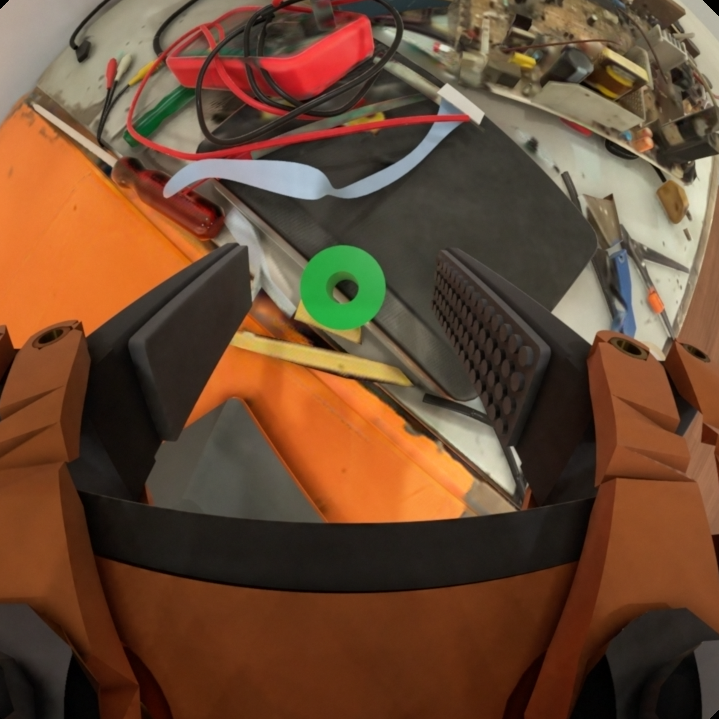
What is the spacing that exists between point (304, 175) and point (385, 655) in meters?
0.119

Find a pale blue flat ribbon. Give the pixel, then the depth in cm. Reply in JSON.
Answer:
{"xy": [264, 170], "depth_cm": 10.9}

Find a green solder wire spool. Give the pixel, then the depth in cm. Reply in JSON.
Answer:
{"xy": [313, 283], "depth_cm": 13.4}

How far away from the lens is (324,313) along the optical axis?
0.136 m

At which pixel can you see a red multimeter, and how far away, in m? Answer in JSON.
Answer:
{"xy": [250, 56], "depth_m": 0.128}

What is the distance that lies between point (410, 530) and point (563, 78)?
0.300 meters

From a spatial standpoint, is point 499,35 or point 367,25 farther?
point 499,35

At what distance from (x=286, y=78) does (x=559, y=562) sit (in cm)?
20.0

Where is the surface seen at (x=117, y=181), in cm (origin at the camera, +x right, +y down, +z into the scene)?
(-16.7, -12.4, 17.6)

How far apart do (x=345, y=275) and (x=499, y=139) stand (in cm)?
13.3

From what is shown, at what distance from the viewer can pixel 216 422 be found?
0.178 m

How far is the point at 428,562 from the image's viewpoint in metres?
0.019

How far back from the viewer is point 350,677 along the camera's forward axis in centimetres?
1.2

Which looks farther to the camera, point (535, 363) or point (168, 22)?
point (168, 22)

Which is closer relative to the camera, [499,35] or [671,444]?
[671,444]

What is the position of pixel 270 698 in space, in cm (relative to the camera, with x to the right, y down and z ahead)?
(-0.4, 1.7, 1.1)

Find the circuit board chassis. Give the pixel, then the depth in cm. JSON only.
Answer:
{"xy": [522, 45], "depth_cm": 16.8}

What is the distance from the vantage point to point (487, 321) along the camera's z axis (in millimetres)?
64

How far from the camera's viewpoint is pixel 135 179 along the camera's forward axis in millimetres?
174

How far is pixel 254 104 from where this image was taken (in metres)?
0.138

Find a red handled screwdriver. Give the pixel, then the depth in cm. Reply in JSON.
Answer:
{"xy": [206, 223], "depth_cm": 17.8}

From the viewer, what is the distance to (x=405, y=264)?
16.4cm
